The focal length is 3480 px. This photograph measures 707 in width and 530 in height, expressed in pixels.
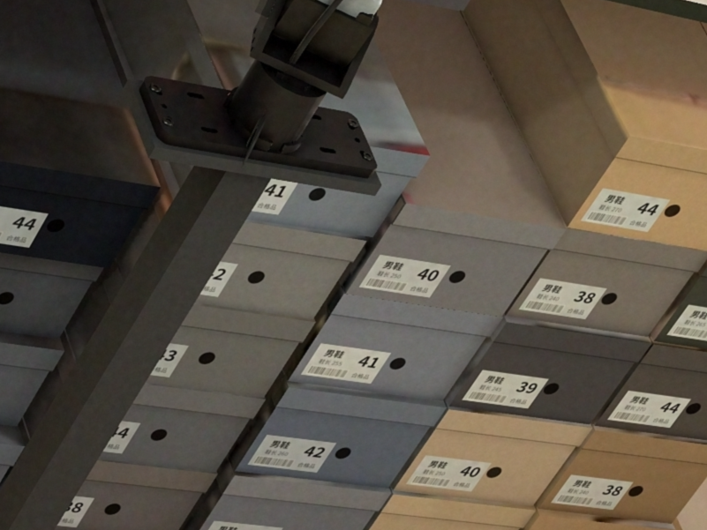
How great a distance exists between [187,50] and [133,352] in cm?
51.6

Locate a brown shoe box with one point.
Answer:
(662, 200)

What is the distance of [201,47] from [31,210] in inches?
8.84

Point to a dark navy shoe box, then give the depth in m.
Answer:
(73, 242), 3.321 m

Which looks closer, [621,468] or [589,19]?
[589,19]

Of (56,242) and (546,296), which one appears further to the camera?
(546,296)

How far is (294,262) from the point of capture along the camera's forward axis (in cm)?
338.7

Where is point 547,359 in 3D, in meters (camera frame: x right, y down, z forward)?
(0.201, 0.098, 3.597)

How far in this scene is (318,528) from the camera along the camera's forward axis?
367.6 cm

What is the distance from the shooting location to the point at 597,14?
3.539 m

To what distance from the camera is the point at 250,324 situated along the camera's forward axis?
3428 mm

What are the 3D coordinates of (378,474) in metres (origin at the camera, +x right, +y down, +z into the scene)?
(0.026, 0.219, 3.647)

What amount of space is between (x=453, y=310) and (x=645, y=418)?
325 millimetres

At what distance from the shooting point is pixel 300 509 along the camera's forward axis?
3643 millimetres

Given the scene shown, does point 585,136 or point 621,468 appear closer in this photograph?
point 585,136

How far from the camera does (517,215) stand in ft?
11.281

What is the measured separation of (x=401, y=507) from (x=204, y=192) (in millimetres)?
961

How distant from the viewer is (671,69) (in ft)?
11.576

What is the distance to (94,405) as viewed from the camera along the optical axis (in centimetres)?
292.6
